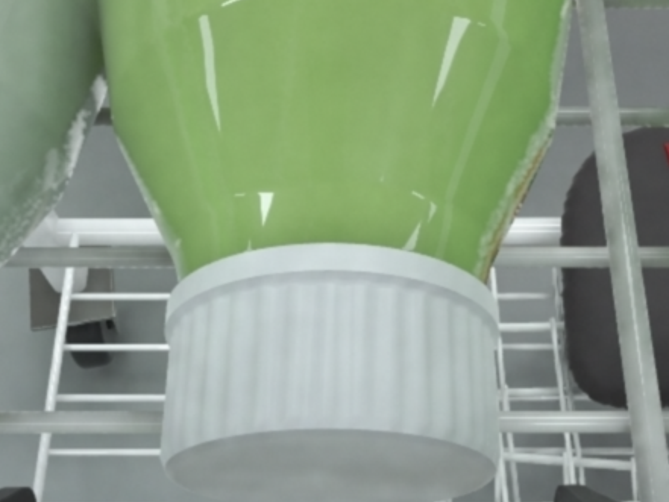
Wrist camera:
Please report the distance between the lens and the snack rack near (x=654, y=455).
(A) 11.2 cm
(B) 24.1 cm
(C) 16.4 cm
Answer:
A
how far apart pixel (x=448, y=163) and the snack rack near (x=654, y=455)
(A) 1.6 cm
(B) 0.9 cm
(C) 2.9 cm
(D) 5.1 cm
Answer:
D
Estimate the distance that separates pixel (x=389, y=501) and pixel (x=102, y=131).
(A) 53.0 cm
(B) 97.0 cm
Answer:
A
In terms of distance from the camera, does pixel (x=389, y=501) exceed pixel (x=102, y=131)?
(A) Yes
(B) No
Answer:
B
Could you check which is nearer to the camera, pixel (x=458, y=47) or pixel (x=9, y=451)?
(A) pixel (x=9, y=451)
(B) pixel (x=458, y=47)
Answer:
B
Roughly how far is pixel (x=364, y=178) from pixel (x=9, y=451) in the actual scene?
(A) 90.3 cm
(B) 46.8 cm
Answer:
B
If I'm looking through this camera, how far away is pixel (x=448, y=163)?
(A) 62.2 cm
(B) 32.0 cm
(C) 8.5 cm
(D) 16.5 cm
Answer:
C
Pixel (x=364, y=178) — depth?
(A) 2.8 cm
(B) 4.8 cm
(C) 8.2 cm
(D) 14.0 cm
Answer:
C
